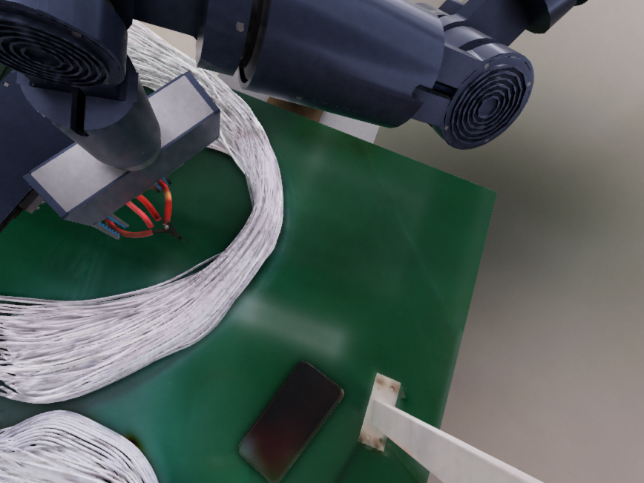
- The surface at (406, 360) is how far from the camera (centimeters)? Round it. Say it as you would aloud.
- Fifty-four centimetres.
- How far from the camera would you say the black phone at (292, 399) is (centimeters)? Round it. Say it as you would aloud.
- Fifty centimetres.
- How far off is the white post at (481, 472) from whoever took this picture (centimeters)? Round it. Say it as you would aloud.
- Twenty-four centimetres.
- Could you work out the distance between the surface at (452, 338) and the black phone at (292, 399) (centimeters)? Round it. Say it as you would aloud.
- Twenty-eight centimetres.
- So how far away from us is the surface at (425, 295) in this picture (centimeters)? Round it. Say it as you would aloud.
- Fifty-eight centimetres.
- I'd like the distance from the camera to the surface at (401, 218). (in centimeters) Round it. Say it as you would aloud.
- Sixty-two centimetres.
